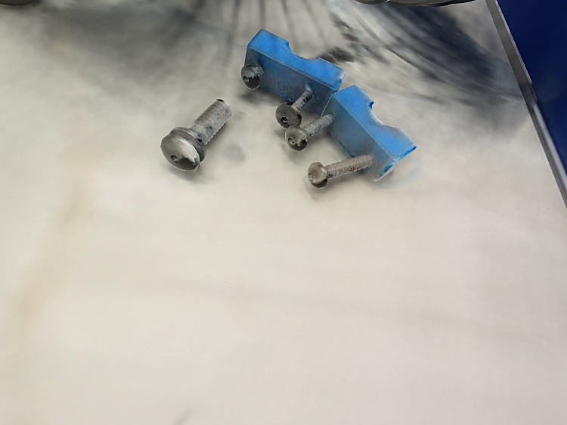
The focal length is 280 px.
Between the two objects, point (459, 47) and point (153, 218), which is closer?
point (153, 218)

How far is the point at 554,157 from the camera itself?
11.1cm

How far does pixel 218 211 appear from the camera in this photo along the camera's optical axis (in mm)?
66

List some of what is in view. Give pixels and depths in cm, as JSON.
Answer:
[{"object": "silver screw", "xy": [175, 147], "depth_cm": 6.0}, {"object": "blue clamp", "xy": [320, 77], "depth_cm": 7.9}, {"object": "blue notched blocks", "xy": [379, 139], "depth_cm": 7.4}]

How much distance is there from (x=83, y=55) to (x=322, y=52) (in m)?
0.08

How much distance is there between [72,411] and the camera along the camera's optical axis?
0.04 meters

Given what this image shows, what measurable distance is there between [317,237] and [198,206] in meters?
0.03

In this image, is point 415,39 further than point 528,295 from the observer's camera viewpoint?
Yes

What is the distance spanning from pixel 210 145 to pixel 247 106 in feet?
0.06

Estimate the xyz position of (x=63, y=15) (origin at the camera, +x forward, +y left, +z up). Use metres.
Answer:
(0.080, 0.063, 0.056)

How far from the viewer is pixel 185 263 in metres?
0.06

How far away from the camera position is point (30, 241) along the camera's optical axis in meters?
0.05

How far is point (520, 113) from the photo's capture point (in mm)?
121

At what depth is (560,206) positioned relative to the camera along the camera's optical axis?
0.327 feet

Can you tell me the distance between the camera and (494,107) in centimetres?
11.8

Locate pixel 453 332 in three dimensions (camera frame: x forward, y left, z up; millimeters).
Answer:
(67, -41, -29)

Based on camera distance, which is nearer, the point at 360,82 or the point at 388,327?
the point at 388,327

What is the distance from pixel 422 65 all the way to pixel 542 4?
79 mm
